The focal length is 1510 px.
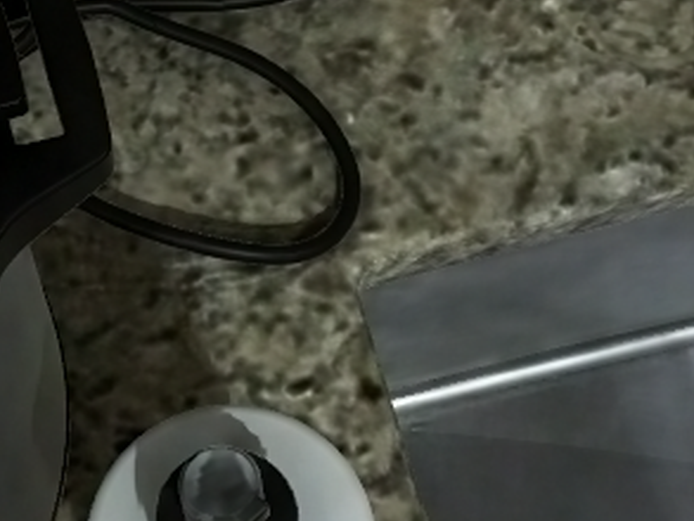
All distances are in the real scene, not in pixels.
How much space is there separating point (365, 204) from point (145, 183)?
3.12 inches

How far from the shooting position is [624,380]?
0.683m

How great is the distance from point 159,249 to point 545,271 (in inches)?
6.08

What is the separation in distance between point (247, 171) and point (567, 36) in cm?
13.0

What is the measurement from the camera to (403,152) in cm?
54.9

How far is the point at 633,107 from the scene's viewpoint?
0.560 m

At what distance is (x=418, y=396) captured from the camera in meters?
0.671

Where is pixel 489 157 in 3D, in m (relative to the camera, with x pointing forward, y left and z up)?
(0.550, -0.050, 0.037)

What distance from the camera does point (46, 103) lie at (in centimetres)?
55.3

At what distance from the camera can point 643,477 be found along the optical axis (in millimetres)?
668

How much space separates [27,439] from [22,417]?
12 mm

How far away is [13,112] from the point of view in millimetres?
324

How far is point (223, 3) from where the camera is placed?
557mm

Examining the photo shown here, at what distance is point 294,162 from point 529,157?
8.4 cm

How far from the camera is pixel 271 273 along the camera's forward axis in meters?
0.527

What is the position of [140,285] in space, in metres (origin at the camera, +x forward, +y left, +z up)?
(0.523, 0.072, -0.009)

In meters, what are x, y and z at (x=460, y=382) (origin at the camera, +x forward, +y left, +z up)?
(0.674, -0.050, -0.054)
